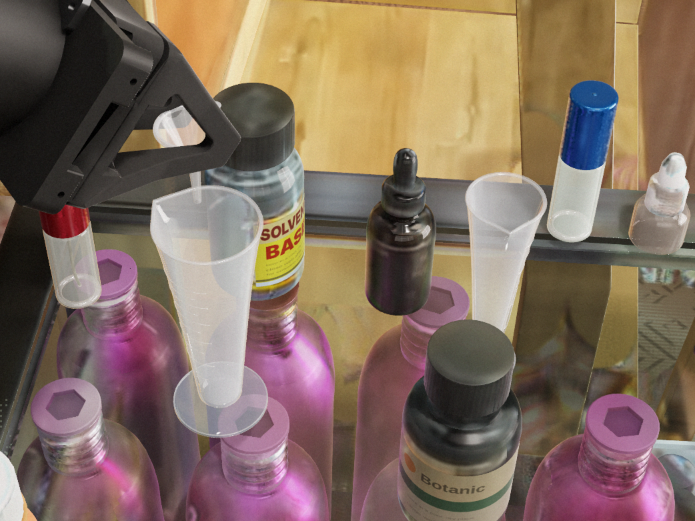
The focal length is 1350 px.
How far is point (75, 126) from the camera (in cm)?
43.1
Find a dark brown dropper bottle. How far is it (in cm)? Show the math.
Pixel: (395, 281)
Endpoints: (365, 256), (432, 260)
Apparent span = √((432 − 365)² + (260 − 256)²) = 67 px
True span ≈ 3.5 cm
Depth = focal length × true span ÷ apparent span = 1350 × 3.5 ÷ 67 = 70.5 cm
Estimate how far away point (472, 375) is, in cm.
55.0
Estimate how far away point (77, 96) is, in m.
0.43
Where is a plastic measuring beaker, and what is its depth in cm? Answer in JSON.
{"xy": [217, 275], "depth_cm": 58.1}
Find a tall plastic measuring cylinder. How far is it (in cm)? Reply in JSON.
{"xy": [493, 248], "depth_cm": 61.5}
